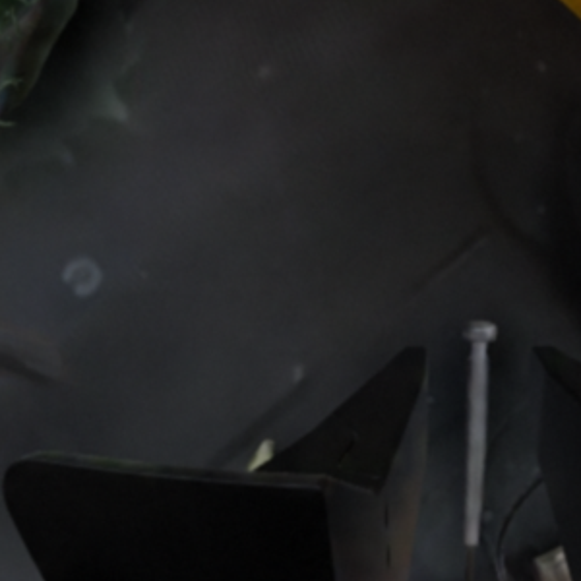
Q1. Looking at this photo, what's the depth of pixel (305, 215) (centimetres)?
A1. Depth: 11.3cm.

Q2. Quick one: depth of pixel (6, 198) (centimetres)?
A2. About 11.4cm from the camera.

Q3. i need the depth for pixel (498, 2)
Use centimetres.
A3. It's roughly 10.4cm from the lens.

Q4. what is distance of pixel (436, 18) to the camera
Use centimetres.
A4. About 10.5cm.

Q5. Looking at this photo, what's the depth of pixel (233, 246) (centimetres)?
A5. About 11.5cm.

Q6. What's the camera depth reading for pixel (142, 262) (centimetres)?
A6. 11.6cm, roughly.

Q7. How much distance separates the camera from pixel (80, 4) (centimetres)?
A7. Around 10.7cm.

